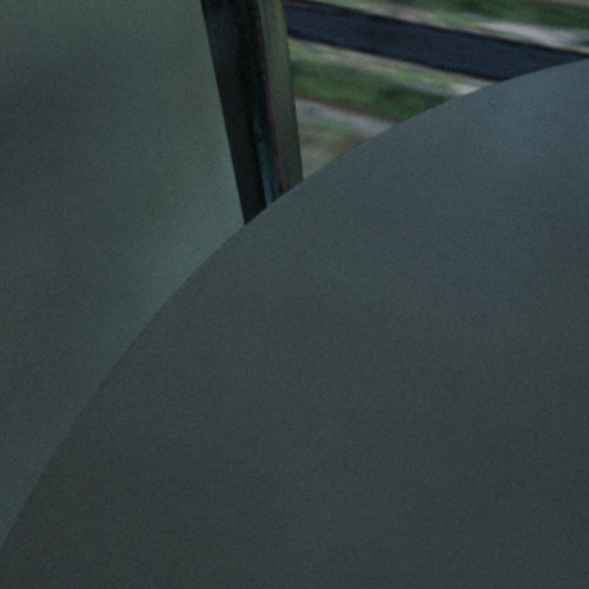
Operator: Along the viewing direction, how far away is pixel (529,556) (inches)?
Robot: 11.3 inches
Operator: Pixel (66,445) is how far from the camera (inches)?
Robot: 13.5 inches
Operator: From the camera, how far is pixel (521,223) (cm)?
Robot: 41.1 centimeters
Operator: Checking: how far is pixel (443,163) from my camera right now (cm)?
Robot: 45.2 centimeters
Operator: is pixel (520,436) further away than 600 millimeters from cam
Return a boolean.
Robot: False
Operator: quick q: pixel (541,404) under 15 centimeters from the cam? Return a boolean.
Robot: False
